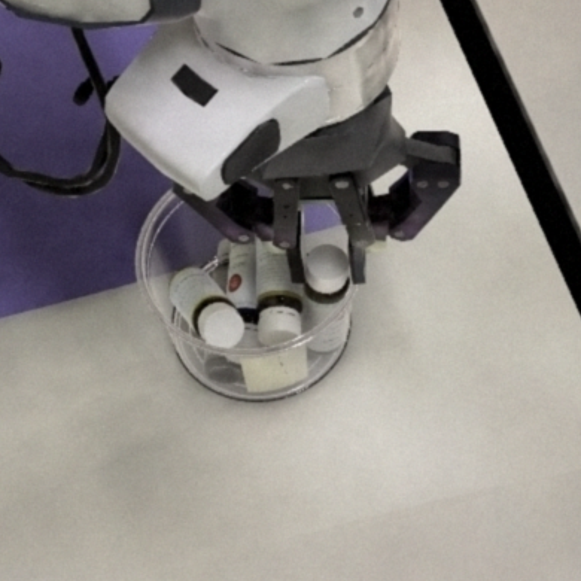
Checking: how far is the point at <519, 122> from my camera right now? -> 137 cm
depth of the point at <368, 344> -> 118 cm
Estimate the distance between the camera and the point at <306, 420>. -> 116 cm
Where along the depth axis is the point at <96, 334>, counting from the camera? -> 119 cm
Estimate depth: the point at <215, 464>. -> 115 cm
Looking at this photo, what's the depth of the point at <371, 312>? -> 119 cm
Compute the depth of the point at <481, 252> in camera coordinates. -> 120 cm
